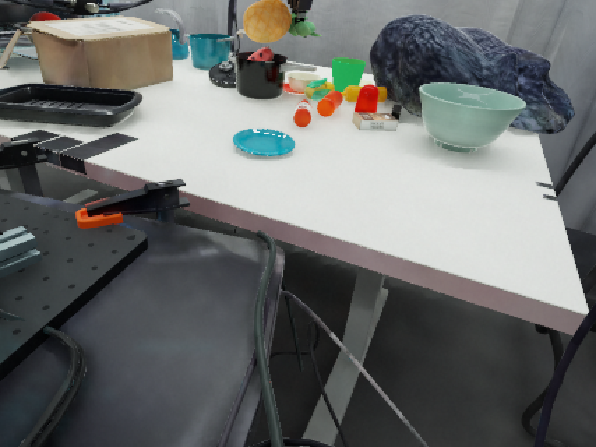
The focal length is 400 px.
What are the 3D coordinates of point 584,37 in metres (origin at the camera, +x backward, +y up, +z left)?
(-1.197, 0.545, -0.835)

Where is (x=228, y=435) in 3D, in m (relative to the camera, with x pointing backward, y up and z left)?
(-0.226, -0.122, 0.040)

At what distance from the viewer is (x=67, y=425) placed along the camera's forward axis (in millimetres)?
226

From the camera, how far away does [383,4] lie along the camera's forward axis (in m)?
1.338

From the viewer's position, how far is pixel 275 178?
54.3cm

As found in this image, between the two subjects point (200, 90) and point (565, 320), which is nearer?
point (565, 320)

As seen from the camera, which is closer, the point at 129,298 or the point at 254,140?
the point at 129,298

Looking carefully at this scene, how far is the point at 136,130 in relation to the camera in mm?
653

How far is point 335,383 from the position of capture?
1.057 metres

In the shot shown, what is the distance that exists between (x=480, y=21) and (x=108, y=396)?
4.676 ft

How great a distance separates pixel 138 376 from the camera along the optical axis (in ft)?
0.848

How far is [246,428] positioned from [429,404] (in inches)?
42.14

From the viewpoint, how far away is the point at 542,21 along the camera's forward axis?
1204 mm

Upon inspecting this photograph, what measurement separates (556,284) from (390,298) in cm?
114.7

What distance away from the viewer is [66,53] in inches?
29.99

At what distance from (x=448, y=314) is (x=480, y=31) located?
37.96 inches

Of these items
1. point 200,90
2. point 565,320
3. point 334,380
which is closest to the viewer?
point 565,320
